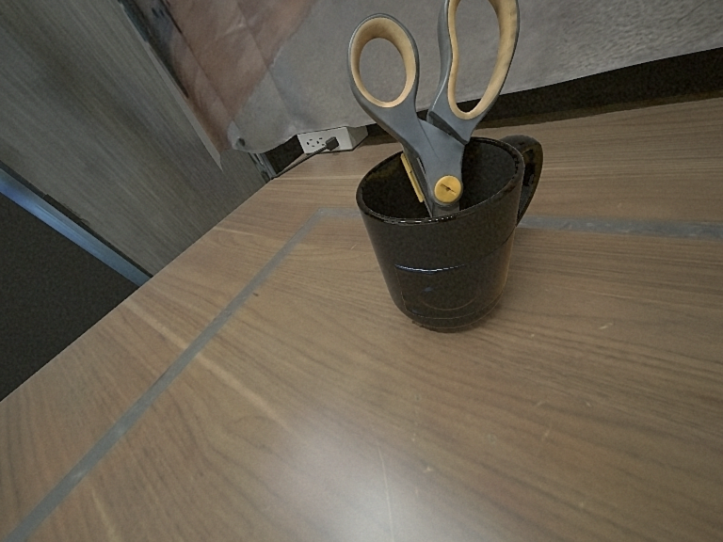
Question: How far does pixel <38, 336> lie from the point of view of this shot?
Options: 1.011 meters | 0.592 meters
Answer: 1.011 meters

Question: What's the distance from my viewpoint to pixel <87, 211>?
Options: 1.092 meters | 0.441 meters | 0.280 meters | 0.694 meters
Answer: 1.092 meters

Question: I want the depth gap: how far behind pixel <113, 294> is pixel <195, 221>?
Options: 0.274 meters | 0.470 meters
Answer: 0.274 meters

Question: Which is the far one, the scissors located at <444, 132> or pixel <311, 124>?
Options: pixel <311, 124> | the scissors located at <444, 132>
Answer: pixel <311, 124>

